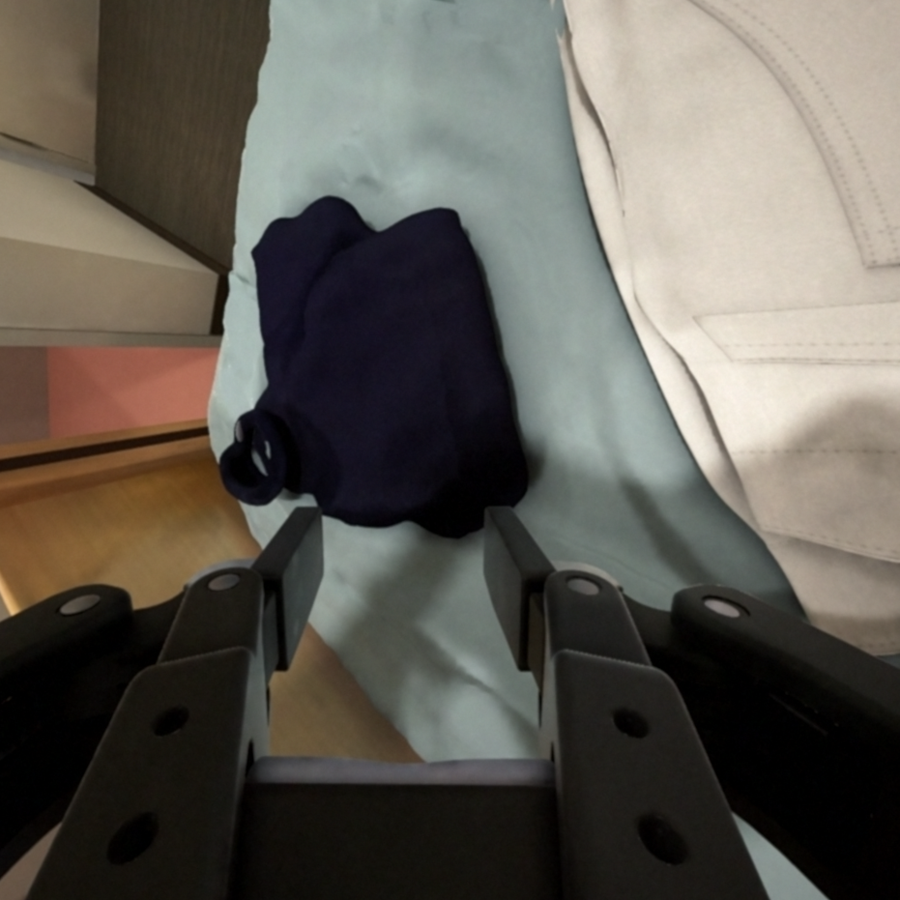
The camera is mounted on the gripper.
(1) Which of the dark navy garment at pixel <384, 393> or pixel <350, 43> is nearest the gripper's fingertips? Tell me briefly.
Solution: That's the dark navy garment at pixel <384, 393>.
(2) In which direction and by how much should the end effector translate sideways to align with pixel <540, 6>? Round it. Tell me briefly.
Solution: 3 inches right.
(3) How far do the arm's fingertips sit from pixel <91, 444>? Round it. Tell me briefly.
Solution: approx 17 inches
(4) Would moving the gripper 3 inches in its pointing direction leave it still before pixel <540, 6>? (yes/no)
Solution: Yes
(5) In the image seen by the wrist camera, must the arm shift upward or downward to aim at pixel <540, 6>? Tell me briefly.
Solution: Up, in the image.
